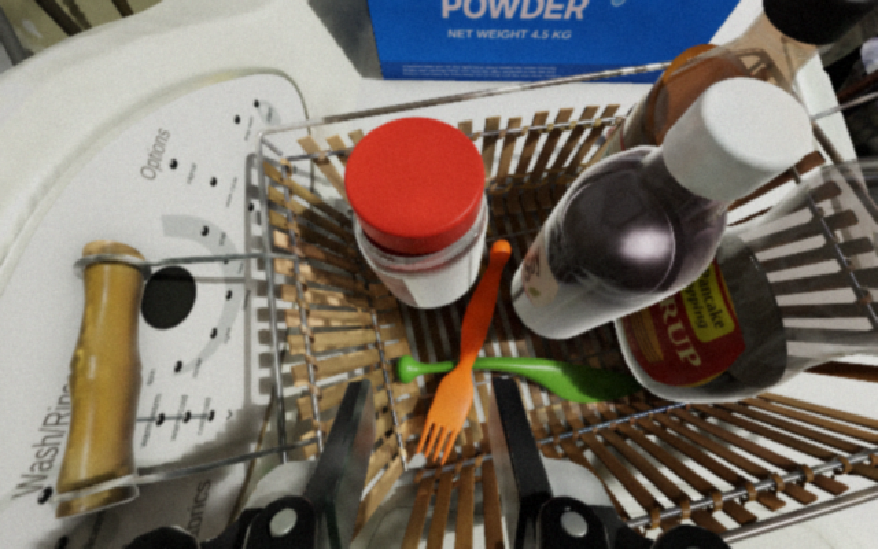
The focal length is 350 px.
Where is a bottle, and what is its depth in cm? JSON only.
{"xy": [741, 143], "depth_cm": 8.8}
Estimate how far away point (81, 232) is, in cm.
15.4
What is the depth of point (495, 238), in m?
0.286
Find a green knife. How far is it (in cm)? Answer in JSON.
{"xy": [597, 390], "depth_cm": 24.5}
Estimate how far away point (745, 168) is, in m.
0.089
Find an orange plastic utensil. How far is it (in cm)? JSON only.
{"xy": [450, 405], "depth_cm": 22.7}
